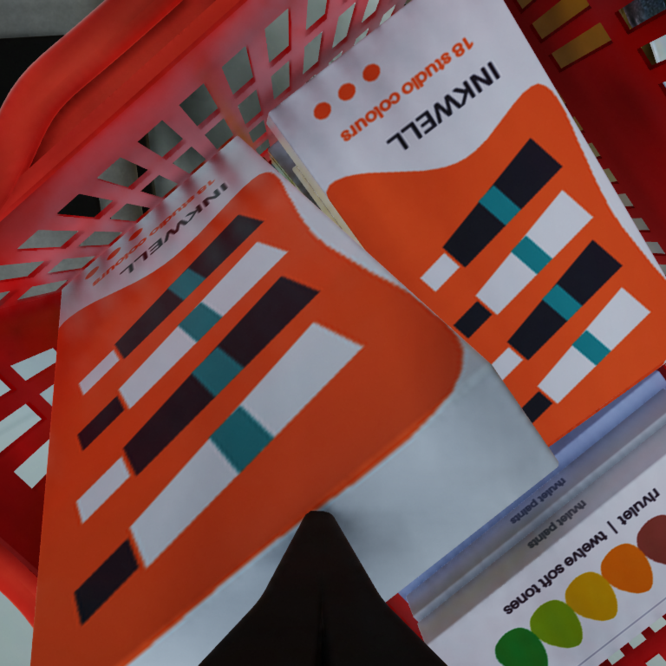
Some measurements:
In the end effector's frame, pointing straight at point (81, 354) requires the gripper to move down.
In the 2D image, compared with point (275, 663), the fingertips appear higher.
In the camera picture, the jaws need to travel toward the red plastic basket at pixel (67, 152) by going up.
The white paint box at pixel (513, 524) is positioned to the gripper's right.
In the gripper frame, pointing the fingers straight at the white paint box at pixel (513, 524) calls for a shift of 12.5 cm right and 18.2 cm down.
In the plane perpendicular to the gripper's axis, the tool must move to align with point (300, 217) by 0.5 cm left and 3.7 cm up.
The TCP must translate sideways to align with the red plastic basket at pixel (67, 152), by 6.9 cm left.
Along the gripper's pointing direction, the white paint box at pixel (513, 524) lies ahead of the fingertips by 21.5 cm.
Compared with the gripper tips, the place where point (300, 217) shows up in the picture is higher.
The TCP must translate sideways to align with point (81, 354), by 8.5 cm left.
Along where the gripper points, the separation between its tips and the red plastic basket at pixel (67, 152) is 8.6 cm.
